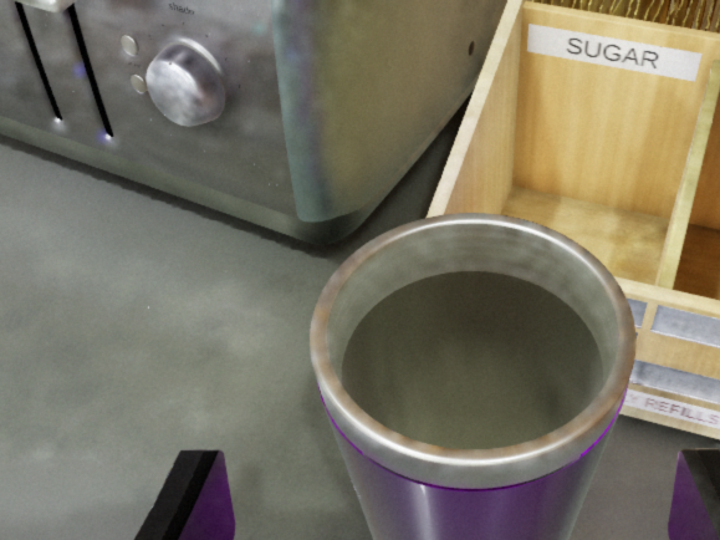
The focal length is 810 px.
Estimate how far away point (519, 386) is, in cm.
27.9
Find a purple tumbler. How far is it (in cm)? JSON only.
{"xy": [458, 483], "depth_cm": 19.0}
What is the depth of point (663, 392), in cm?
34.9
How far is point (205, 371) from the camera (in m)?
0.394
